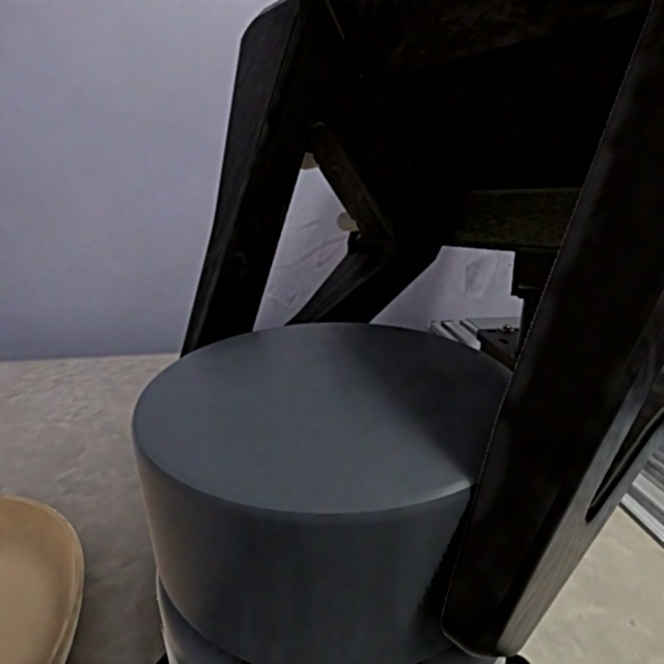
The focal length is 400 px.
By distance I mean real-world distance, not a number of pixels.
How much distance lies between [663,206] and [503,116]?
0.06m

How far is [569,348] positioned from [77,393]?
0.47 metres

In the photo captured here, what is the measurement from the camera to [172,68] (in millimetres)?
478

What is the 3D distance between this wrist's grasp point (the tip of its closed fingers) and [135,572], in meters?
0.18

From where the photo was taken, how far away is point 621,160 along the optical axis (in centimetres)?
3.0

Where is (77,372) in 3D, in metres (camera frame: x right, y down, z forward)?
(-0.289, 0.046, 0.452)

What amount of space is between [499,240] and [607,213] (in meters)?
0.07

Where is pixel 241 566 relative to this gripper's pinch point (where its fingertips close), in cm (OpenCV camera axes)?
(-1.0, -5.0, -4.8)

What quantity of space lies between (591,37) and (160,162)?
21.48 inches

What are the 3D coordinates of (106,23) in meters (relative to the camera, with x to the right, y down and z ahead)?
(-0.259, -0.355, 0.458)

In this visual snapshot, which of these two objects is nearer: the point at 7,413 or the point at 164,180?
the point at 7,413

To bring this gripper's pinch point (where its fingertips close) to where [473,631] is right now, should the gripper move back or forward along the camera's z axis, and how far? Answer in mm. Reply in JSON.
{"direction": "back", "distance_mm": 51}

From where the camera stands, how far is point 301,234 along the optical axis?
0.56 m

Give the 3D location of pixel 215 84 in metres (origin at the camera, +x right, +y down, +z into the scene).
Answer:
(-0.143, -0.302, 0.488)

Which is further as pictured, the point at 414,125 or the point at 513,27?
the point at 414,125

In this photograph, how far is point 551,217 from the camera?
0.281 ft

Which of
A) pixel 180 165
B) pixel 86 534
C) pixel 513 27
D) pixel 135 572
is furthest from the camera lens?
pixel 180 165

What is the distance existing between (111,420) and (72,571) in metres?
0.18

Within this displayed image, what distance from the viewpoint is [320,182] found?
535mm

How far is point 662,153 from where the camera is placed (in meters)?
0.03

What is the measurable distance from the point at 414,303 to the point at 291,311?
186 mm

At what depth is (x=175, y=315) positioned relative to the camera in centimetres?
57.6

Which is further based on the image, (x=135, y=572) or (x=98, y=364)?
(x=98, y=364)

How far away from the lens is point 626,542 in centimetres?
22.3

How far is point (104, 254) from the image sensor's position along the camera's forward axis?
540 millimetres

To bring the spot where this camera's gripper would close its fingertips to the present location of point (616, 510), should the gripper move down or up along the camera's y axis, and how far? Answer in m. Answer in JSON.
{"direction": "down", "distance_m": 0.040}

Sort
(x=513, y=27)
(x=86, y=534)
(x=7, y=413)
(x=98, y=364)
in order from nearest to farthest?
(x=513, y=27) → (x=86, y=534) → (x=7, y=413) → (x=98, y=364)
